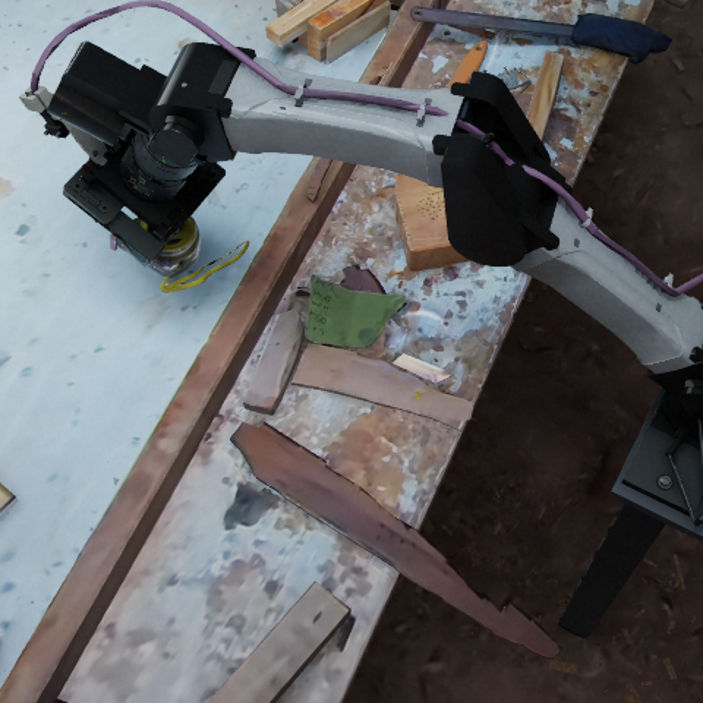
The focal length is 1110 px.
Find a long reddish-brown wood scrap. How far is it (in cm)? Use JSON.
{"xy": [308, 489], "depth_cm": 106.4}
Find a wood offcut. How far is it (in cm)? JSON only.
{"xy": [317, 630], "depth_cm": 99.0}
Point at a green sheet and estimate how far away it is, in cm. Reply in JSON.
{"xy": [336, 305], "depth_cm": 115.5}
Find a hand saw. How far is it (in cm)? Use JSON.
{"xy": [624, 41], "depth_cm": 133.9}
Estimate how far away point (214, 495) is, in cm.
106.5
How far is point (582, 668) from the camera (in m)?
1.79
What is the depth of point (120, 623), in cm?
100.5
